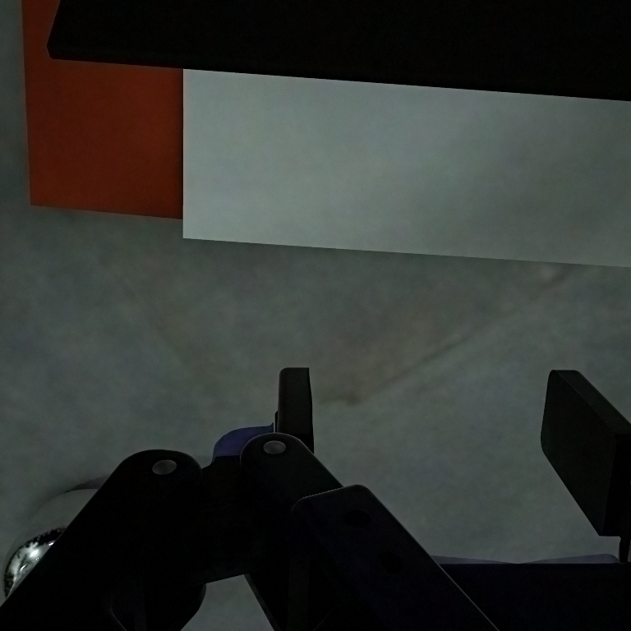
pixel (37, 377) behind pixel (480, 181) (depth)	5 in
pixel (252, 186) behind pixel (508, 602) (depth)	6 in
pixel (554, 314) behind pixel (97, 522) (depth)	10 in
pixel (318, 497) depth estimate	4 in
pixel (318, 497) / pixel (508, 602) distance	1 in
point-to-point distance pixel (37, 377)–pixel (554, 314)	10 in
